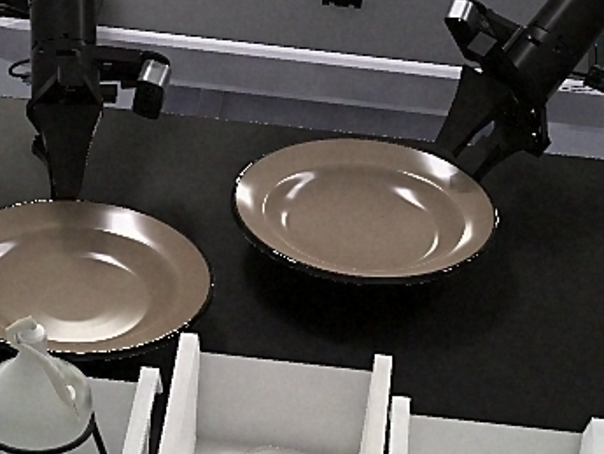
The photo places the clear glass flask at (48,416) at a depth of 1.93 m.
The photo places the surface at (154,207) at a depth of 2.45 m.
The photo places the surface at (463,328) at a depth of 2.33 m.
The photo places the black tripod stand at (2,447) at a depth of 1.94 m.
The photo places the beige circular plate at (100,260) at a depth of 2.32 m.
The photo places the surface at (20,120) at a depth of 2.56 m.
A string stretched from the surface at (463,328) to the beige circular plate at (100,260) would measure 0.31 m.
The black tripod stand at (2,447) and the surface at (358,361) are 0.43 m apart.
